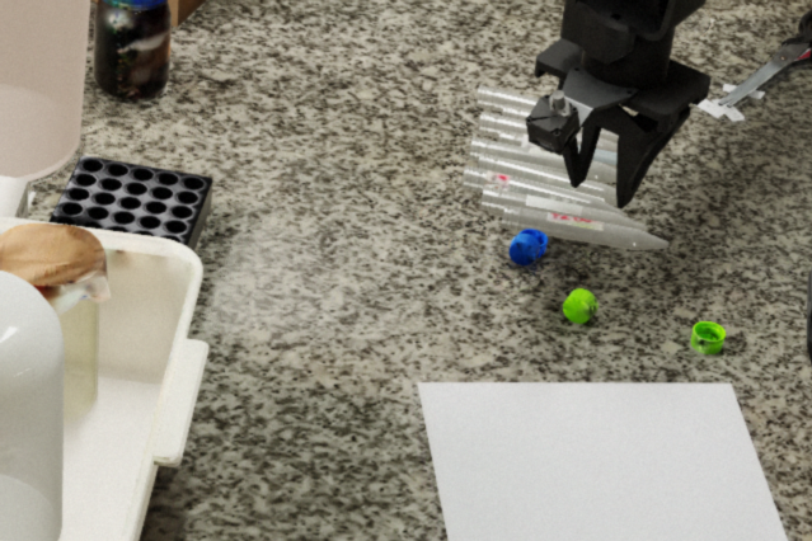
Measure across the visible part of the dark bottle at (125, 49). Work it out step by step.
Real size ≈ 5.5 cm
Edges: (94, 49), (170, 50)
Size in pixels = sqrt((170 - 94)^2 + (50 - 49)^2) = 76 px
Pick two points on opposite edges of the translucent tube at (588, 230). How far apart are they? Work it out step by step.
Real size ≈ 12.0 cm
Edges: (501, 216), (669, 244)
Size in pixels = sqrt((669 - 501)^2 + (244 - 216)^2) = 170 px
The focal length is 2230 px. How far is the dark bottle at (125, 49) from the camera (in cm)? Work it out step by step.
Distance = focal length * real size / size in pixels = 2230 * 5.5 / 76 = 161.4 cm
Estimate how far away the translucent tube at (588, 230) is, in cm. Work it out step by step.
Distance = focal length * real size / size in pixels = 2230 * 12.0 / 170 = 157.4 cm
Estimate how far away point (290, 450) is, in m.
1.359
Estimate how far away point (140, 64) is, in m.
1.615
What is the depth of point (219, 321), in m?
1.447
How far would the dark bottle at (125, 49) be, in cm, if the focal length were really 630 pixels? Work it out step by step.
Distance = focal length * real size / size in pixels = 630 * 5.5 / 76 = 45.6 cm
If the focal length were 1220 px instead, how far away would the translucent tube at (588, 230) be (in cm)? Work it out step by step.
Distance = focal length * real size / size in pixels = 1220 * 12.0 / 170 = 86.1 cm
